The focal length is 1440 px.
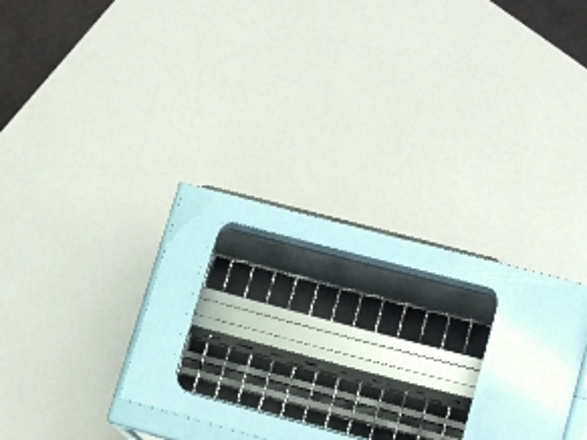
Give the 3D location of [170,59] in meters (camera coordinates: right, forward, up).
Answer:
(-0.109, 1.296, 0.142)

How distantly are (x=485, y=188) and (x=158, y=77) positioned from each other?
305 mm

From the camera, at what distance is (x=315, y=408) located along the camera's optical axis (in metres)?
1.14

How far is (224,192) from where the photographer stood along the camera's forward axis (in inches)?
42.46

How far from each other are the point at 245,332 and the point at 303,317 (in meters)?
0.04

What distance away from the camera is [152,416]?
3.287 feet

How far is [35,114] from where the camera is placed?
4.217ft

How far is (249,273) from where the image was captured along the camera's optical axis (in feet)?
3.89

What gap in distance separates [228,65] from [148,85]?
0.07m

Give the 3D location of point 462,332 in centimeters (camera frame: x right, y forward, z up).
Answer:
(13.7, 116.7, -9.1)

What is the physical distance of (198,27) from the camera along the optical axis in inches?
51.31

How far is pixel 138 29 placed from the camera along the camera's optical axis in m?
1.30

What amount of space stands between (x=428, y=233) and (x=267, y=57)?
215 millimetres

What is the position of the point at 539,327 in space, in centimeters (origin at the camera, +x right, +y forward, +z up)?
(17.2, 100.6, -7.5)

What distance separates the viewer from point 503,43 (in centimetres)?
129.0

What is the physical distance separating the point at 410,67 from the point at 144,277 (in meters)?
0.30

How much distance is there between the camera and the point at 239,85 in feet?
4.22
